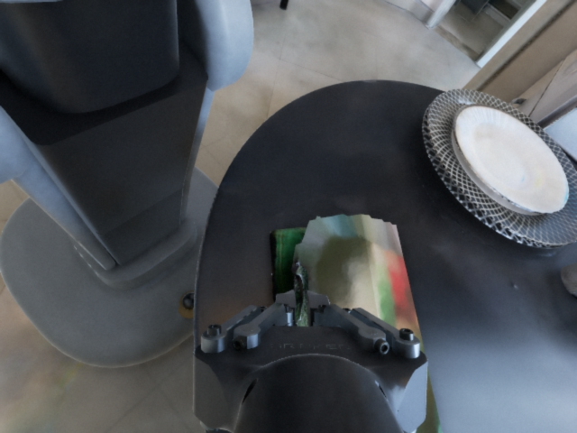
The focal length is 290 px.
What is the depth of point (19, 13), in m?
0.149
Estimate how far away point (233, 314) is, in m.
0.247
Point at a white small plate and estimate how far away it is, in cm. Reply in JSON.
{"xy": [476, 127], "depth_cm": 43.0}
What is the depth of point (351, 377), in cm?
7.9
